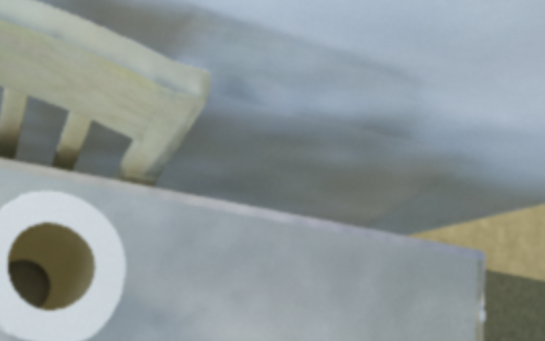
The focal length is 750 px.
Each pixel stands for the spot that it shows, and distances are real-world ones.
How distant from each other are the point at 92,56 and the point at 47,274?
0.688 ft

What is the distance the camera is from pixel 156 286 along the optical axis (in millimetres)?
696

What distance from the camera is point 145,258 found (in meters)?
0.698

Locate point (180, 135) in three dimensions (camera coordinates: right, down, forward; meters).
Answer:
(-0.081, -0.031, 0.654)

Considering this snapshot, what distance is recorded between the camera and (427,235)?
1.708m

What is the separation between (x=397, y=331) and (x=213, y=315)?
0.195 metres

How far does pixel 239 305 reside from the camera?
0.723 meters

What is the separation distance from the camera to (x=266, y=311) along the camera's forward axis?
0.732 m

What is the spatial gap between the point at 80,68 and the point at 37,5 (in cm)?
6.1

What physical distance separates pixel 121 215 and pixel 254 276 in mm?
143

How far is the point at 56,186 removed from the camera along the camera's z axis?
679 millimetres

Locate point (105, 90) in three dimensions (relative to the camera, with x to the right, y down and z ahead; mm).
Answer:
(-140, -67, 614)

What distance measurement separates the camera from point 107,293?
0.402 m

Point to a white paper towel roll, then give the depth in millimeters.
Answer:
[58,237], 463 millimeters

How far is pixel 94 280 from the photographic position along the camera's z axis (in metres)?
0.401
